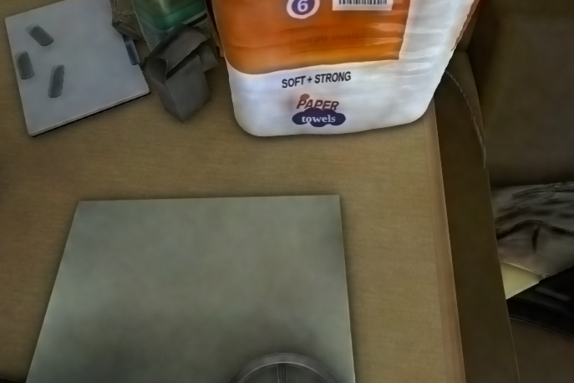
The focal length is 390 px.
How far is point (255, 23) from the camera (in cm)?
41.5
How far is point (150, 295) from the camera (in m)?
0.456
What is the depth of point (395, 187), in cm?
55.1
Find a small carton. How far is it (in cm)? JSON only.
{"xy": [190, 91], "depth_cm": 58.3}
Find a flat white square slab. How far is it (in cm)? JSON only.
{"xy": [97, 65], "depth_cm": 66.0}
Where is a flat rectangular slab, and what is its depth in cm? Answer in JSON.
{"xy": [112, 316], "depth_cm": 44.5}
